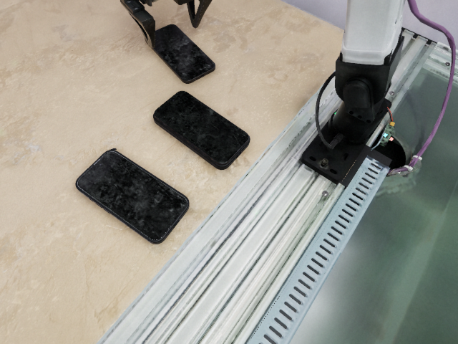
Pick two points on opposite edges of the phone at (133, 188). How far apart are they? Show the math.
True size ~ 7.1 cm
Edges: (116, 214), (146, 172)
Size in pixels = sqrt((146 - 116)**2 + (214 - 172)**2) = 52 px
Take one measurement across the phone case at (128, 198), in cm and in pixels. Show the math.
True size ~ 7.7 cm
Edges: (116, 217), (148, 171)
Size in pixels = sqrt((148 - 116)**2 + (217 - 171)**2) = 56 px
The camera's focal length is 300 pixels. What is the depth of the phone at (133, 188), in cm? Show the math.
Distance from the camera = focal length * true size / size in pixels = 300 * 7.1 / 52 = 41.0 cm
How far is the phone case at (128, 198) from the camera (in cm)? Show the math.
Distance from the camera = focal length * true size / size in pixels = 300 * 7.7 / 56 = 41.2 cm
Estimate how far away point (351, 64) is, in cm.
36.7
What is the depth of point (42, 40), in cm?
56.4
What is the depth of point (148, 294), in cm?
37.3
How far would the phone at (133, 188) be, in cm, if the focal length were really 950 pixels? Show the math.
Distance from the camera = focal length * true size / size in pixels = 950 * 7.1 / 52 = 129.7 cm
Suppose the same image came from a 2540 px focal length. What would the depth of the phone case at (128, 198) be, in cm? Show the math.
Distance from the camera = focal length * true size / size in pixels = 2540 * 7.7 / 56 = 349.2 cm
